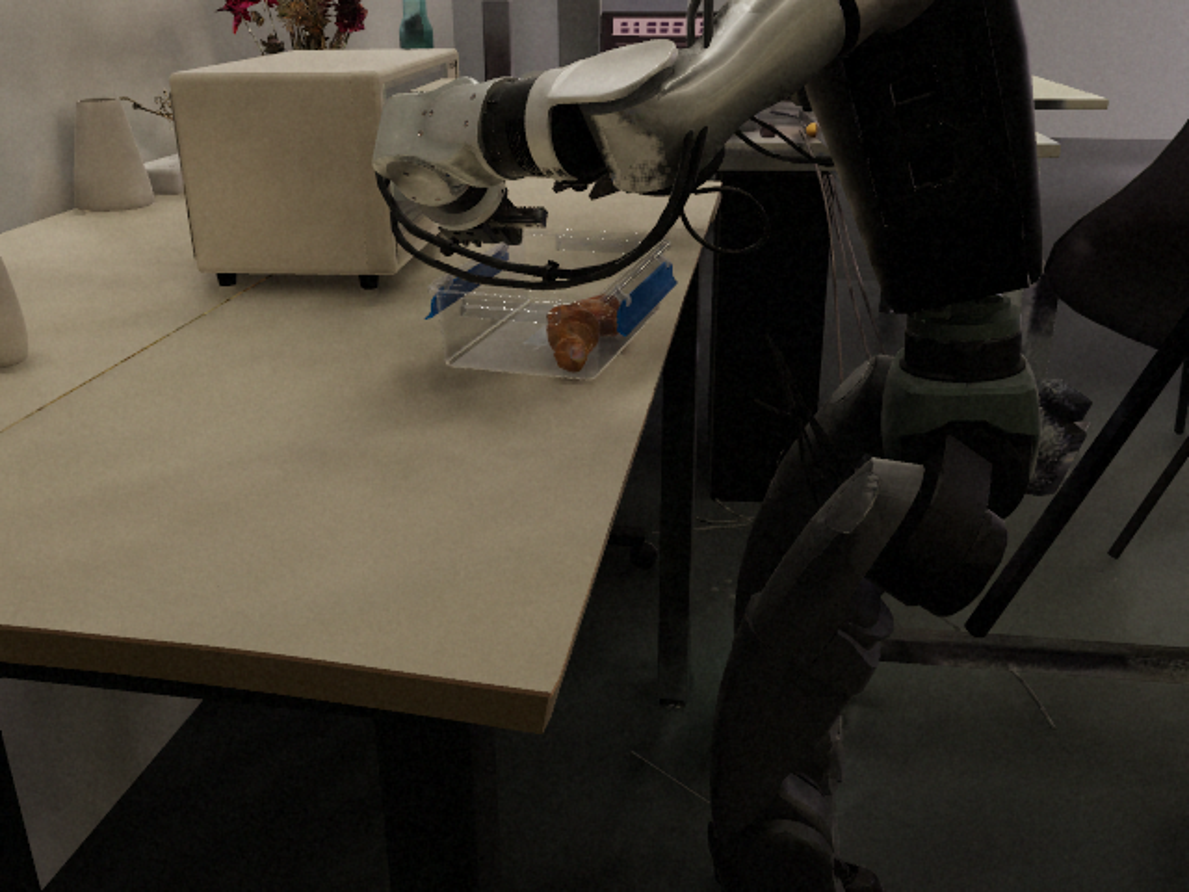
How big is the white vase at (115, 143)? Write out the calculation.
Actual size ≈ 13.0 cm
Opposite edges: (115, 98), (115, 211)
Size in the image = 211 − 98 = 113 px
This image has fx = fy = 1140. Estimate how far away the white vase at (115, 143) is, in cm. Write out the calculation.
Distance = focal length × actual size ÷ size in the image = 1140 × 13.0 ÷ 113 = 131.2 cm
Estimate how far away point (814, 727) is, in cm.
88.7
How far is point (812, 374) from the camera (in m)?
2.287
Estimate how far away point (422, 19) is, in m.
2.112
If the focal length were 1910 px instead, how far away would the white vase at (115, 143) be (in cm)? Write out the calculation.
Distance = focal length × actual size ÷ size in the image = 1910 × 13.0 ÷ 113 = 219.7 cm
